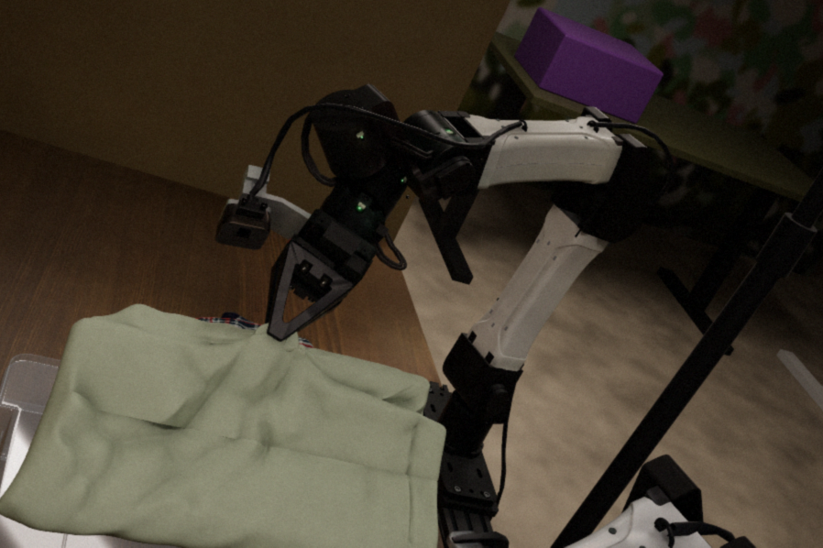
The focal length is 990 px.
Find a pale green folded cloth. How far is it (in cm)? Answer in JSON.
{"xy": [272, 423], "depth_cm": 82.0}
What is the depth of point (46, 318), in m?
1.16
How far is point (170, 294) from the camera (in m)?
1.31
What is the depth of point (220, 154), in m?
1.59
